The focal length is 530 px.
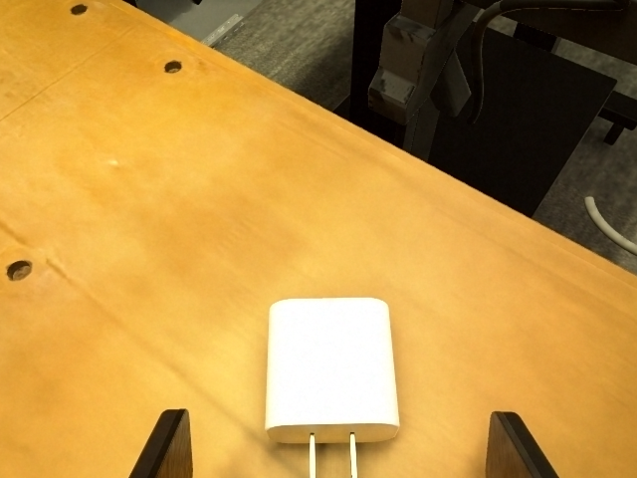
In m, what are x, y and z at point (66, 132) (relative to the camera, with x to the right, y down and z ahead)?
(-0.124, -0.052, 0.262)

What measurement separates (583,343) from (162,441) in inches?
6.29

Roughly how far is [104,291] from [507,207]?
17.5cm

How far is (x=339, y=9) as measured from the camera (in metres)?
1.528

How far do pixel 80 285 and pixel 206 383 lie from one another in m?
0.069

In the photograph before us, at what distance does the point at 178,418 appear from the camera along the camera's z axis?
12.5cm

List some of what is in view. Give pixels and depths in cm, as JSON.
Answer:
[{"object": "white charger plug adapter", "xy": [326, 348], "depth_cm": 17.2}]

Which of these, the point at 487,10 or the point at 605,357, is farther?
the point at 487,10

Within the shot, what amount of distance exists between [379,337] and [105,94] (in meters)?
0.198

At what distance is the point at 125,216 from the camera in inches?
9.24

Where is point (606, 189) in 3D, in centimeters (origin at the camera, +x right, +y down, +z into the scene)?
(63.8, -10.9, 117.6)

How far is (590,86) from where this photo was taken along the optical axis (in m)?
1.065

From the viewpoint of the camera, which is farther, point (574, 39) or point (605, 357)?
point (574, 39)

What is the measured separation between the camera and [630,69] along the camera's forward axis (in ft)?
4.541

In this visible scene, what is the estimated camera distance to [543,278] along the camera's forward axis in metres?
0.217

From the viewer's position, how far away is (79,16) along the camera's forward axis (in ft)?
1.020

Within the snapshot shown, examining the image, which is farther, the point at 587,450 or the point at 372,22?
the point at 372,22

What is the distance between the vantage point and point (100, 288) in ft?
0.709
